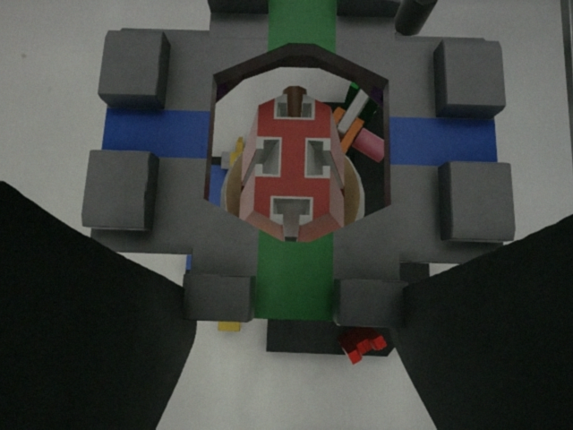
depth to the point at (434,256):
8.9 cm
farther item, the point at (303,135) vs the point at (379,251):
The point at (303,135)
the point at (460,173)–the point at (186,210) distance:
7.3 cm
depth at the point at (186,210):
9.0 cm
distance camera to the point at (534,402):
4.1 cm
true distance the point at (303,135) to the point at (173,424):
24.8 cm
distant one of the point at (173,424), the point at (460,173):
The point at (173,424)
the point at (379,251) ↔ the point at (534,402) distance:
5.0 cm
